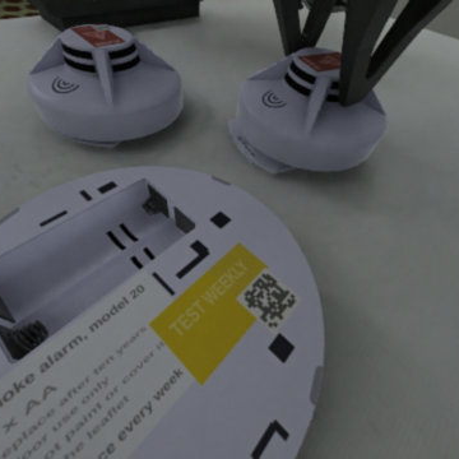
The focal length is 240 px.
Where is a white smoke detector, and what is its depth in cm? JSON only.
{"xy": [307, 80], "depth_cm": 13.0}
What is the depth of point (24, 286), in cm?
7.2
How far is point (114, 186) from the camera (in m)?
0.081
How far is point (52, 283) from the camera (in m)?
0.074
